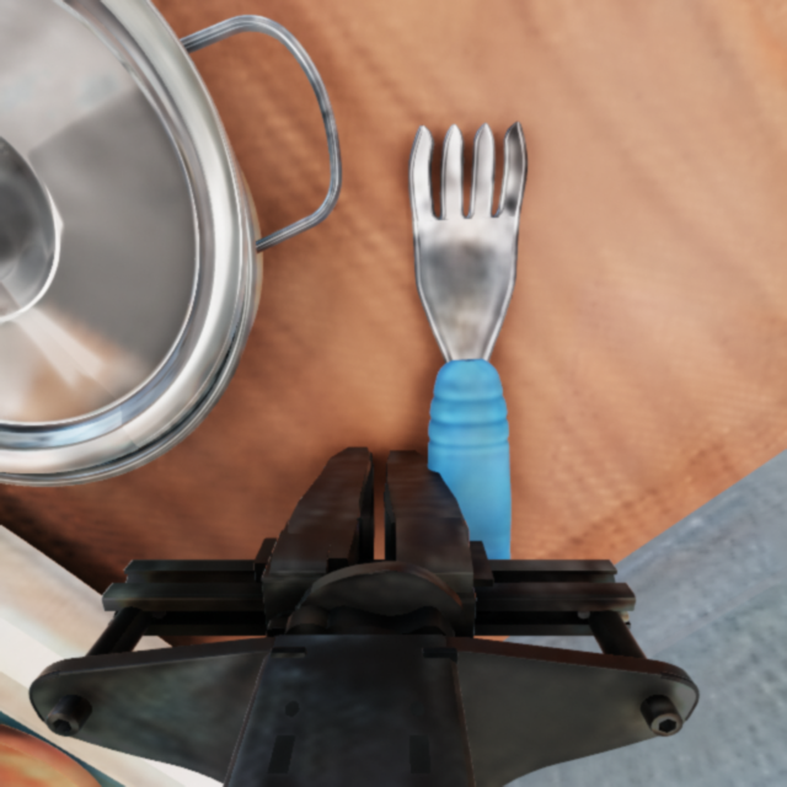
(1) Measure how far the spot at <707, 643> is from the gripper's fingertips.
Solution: About 16.2 cm
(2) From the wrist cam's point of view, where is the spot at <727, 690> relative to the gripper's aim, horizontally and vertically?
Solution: 13.0 cm right, 9.3 cm down
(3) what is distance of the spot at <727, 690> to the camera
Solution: About 16.6 cm
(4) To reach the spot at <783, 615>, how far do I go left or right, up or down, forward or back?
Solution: 15.5 cm right, 6.8 cm down, 2.1 cm forward
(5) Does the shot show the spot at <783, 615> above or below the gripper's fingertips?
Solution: Below
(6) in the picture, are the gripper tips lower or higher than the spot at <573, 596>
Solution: Higher
